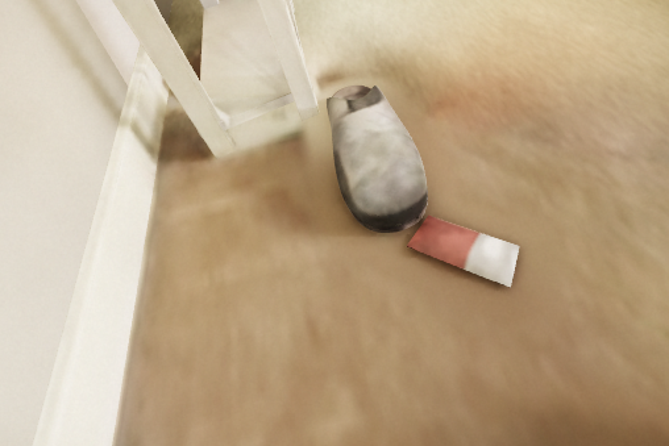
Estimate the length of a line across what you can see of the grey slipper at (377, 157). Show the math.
Real span ≈ 10.5 cm
Endpoints: (334, 166), (417, 150)
Span in the image = √((417 - 334)² + (166 - 150)²) = 85 px
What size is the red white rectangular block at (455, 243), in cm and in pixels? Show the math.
Real span ≈ 11.0 cm
Endpoints: (418, 228), (514, 267)
Span in the image = √((514 - 418)² + (267 - 228)²) = 104 px
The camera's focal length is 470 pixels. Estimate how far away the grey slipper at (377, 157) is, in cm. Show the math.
Distance from the camera = focal length · real span / span in the image = 470 · 10.5 / 85 = 58.1 cm
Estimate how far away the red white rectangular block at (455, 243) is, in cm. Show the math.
Distance from the camera = focal length · real span / span in the image = 470 · 11.0 / 104 = 49.7 cm
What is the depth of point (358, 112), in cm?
60.3
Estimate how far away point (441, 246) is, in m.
0.513
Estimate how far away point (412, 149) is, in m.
0.577
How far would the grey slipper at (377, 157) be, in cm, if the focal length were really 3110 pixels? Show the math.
Distance from the camera = focal length · real span / span in the image = 3110 · 10.5 / 85 = 384.2 cm
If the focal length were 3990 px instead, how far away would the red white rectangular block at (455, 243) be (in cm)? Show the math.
Distance from the camera = focal length · real span / span in the image = 3990 · 11.0 / 104 = 422.0 cm
